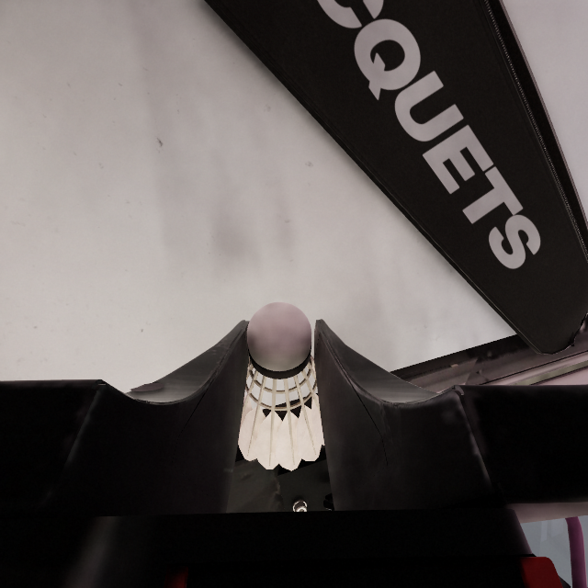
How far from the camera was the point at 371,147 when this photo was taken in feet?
0.786

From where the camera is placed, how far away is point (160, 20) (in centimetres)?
20.3

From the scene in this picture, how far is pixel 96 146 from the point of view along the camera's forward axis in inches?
8.15

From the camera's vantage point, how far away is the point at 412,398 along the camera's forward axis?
6.1cm

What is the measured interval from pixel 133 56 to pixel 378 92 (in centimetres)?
16.4

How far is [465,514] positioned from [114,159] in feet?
0.814

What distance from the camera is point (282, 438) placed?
0.509ft

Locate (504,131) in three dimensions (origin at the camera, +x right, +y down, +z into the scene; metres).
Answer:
(0.172, -0.132, 0.267)

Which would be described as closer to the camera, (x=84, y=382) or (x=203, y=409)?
(x=84, y=382)

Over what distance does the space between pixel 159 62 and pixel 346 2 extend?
0.431 feet

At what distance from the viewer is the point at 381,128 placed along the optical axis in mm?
241

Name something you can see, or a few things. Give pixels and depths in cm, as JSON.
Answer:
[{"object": "shuttlecock", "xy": [288, 345], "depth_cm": 11.9}]

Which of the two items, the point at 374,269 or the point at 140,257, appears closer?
the point at 140,257

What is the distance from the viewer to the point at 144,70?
206mm

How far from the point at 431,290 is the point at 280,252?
138 mm

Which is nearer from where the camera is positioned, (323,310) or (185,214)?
(185,214)

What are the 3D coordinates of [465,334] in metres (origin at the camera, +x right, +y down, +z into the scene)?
(0.158, 0.038, 0.302)

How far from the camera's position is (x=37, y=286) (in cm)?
21.3
